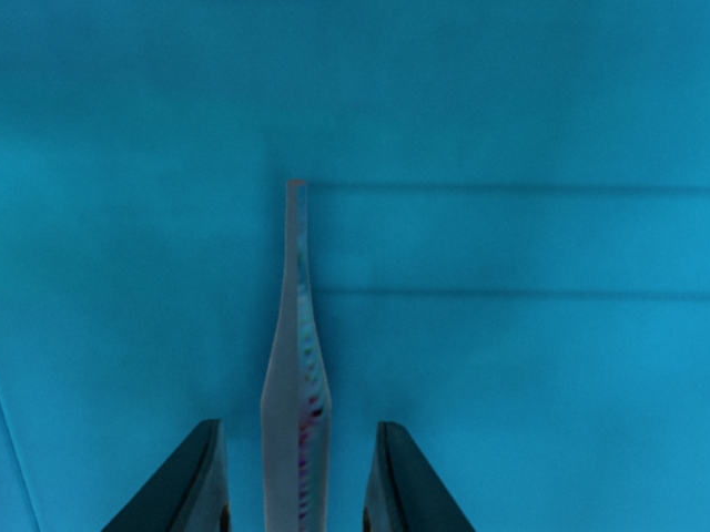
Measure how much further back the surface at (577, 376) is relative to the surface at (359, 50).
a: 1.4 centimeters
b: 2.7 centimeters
b

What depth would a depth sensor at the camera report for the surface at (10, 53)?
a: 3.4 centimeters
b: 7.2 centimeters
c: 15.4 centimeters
b

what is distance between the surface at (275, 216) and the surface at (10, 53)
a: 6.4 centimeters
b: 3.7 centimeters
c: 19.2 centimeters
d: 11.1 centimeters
b

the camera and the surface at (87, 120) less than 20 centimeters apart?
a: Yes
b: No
a

